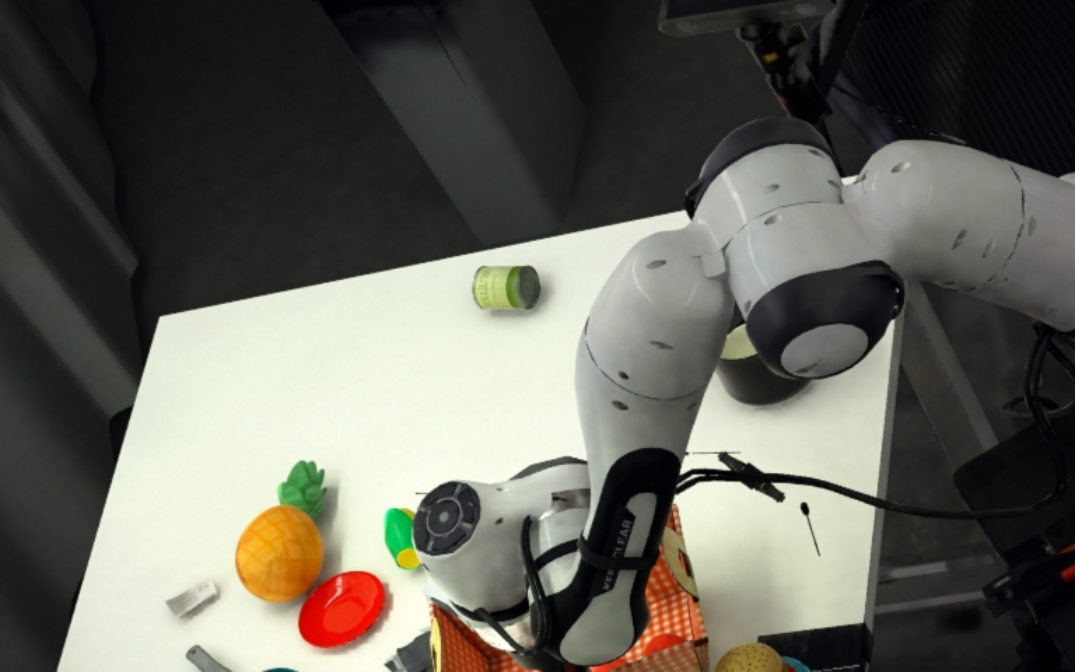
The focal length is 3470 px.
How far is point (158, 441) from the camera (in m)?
3.848
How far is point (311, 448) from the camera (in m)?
3.733
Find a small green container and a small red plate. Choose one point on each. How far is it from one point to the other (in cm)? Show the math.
Small green container: pixel (494, 282), depth ≈ 372.4 cm
Small red plate: pixel (361, 592), depth ≈ 354.5 cm
Gap across the image ≈ 34.7 cm
Depth gap = 372.4 - 354.5 = 17.9 cm
Distance = √(gap across the image² + depth gap²) = √(34.7² + 17.9²) = 39.0 cm
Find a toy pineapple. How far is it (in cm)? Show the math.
Location: (287, 552)
Edge pixels: (262, 512), (323, 558)
Apparent span = √((323 - 262)² + (558 - 512)²) = 76 px
Actual span ≈ 7.8 cm
Distance from the camera = focal length · actual span / apparent span = 3470 · 7.8 / 76 = 356.1 cm
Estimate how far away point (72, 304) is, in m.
4.953
